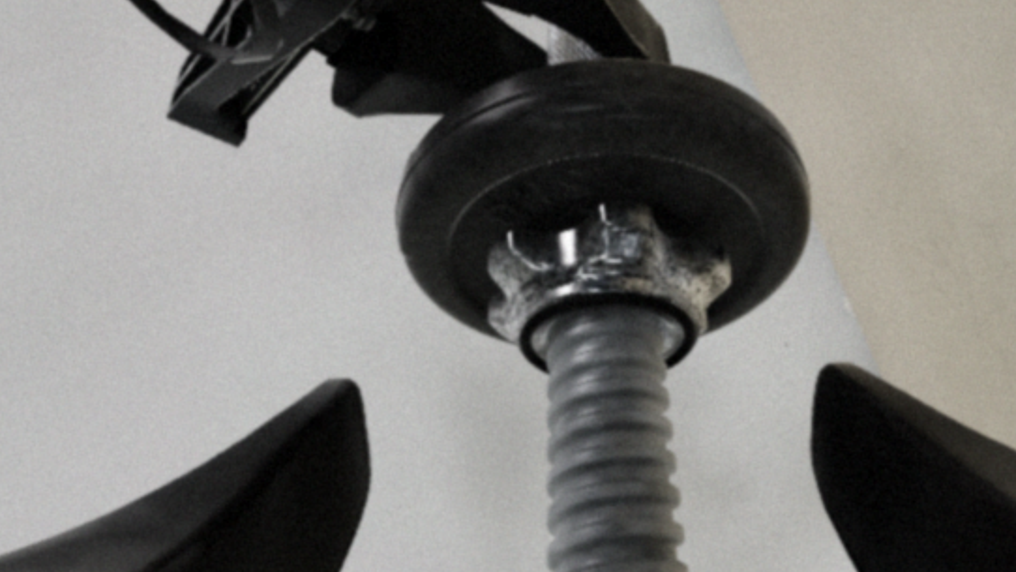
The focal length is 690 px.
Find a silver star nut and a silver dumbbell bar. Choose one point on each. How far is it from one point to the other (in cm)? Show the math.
Silver star nut: at (563, 270), depth ≈ 13.4 cm
Silver dumbbell bar: at (621, 486), depth ≈ 11.5 cm
Gap in the image plane ≈ 3.7 cm
Depth gap = 13.4 - 11.5 = 1.9 cm
Distance = √(gap in the image plane² + depth gap²) = √(3.7² + 1.9²) = 4.2 cm
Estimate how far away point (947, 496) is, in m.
0.08
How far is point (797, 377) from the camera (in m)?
0.58
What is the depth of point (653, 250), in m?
0.13
